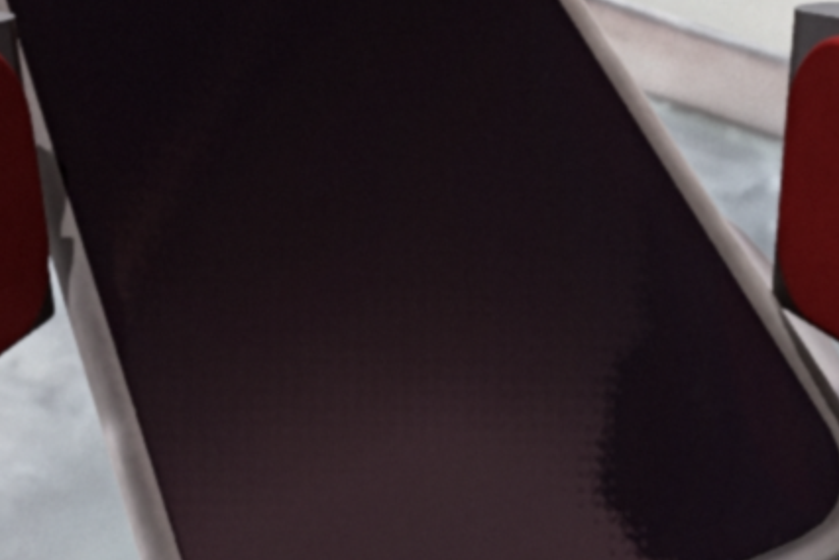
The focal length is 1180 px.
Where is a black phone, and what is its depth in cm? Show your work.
Position in the image: (429, 395)
Endpoints: (75, 336), (683, 156)
Size in pixels = √((683 - 75)² + (336 - 156)²) = 634 px
Actual size ≈ 7.6 cm
Depth = focal length · actual size / size in pixels = 1180 · 7.6 / 634 = 14.1 cm
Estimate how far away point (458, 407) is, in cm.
12.9
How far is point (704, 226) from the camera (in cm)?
14.2
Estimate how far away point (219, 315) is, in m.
0.13
